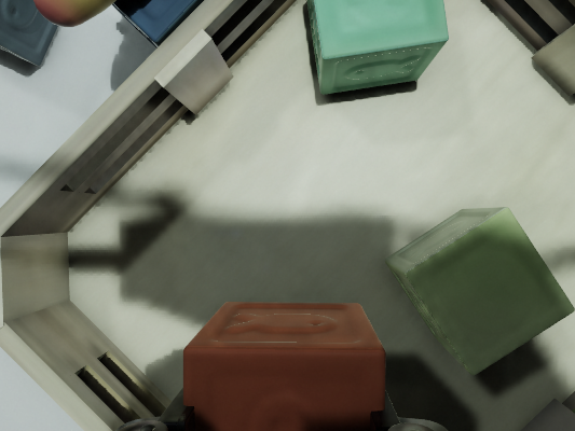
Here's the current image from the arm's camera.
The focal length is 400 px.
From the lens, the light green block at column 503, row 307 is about 0.17 m away.
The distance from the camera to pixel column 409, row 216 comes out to 0.22 m.
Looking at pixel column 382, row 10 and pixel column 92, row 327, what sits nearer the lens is pixel column 382, row 10.
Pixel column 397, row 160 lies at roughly 0.22 m from the camera.
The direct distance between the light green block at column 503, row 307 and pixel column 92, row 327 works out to 0.21 m.
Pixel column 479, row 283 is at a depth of 0.17 m.
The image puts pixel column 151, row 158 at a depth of 0.23 m.
